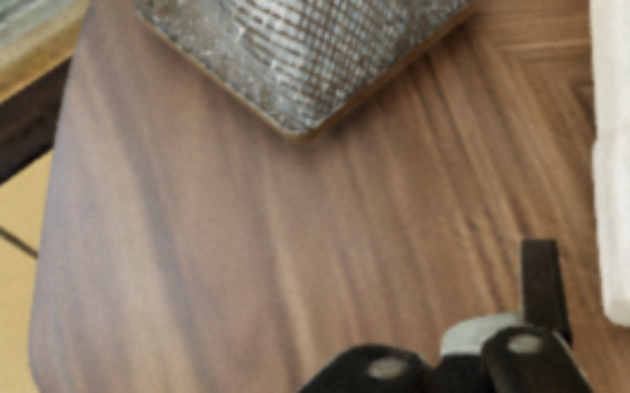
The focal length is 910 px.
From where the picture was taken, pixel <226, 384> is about 21 centimeters away.
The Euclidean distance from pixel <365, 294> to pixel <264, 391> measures 3 centimeters.
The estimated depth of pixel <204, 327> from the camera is 22 centimeters.
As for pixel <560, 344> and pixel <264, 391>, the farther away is pixel <264, 391>.
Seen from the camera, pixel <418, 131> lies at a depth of 24 centimeters.
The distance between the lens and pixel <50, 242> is 24 centimeters.
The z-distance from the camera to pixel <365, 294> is 21 centimeters.
